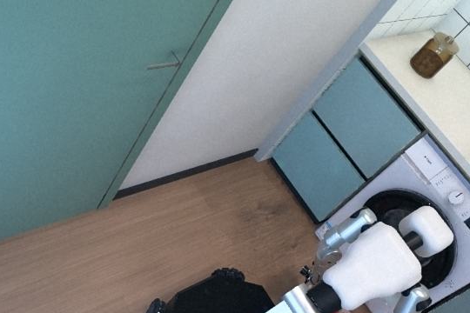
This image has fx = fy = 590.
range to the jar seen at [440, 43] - 8 feet
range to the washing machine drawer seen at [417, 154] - 8 feet
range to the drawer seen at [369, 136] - 9 feet
